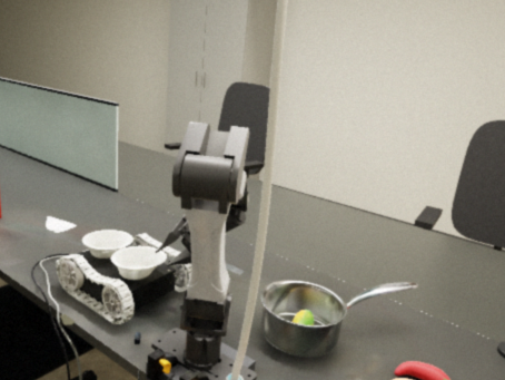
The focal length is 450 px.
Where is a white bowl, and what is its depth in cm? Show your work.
Pixel: (125, 260)
Opposite edges: (113, 262), (161, 262)
Span in the image = 161 - 113 = 48 px
True span ≈ 10.3 cm
Distance from the camera = focal length × true span / span in the image = 450 × 10.3 / 48 = 96.6 cm
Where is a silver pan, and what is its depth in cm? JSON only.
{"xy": [308, 339], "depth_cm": 89.3}
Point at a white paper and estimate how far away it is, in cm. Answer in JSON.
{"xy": [67, 225], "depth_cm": 143.8}
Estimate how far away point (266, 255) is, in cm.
135.5
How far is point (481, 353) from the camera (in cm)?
97.6
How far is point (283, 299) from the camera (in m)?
1.044
